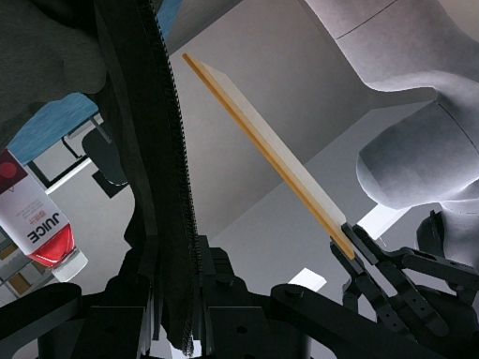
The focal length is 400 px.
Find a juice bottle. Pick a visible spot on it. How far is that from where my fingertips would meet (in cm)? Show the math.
Where the fingertips would meet: at (176, 266), depth ≈ 15.0 cm
Juice bottle: at (9, 191), depth ≈ 44.4 cm
Forward = object depth − fingertip depth = 44.4 − 15.0 = 29.4 cm
Right of the fingertips ≈ -19.4 cm
Down from the fingertips ≈ -1.3 cm
Total distance = √(forward² + right² + down²) = √(29.4² + (-19.4)² + (-1.3)²) = 35.2 cm
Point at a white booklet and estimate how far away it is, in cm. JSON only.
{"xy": [334, 227], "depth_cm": 31.6}
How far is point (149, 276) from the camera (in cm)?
11.9
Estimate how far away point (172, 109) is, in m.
0.10
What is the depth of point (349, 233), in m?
0.33
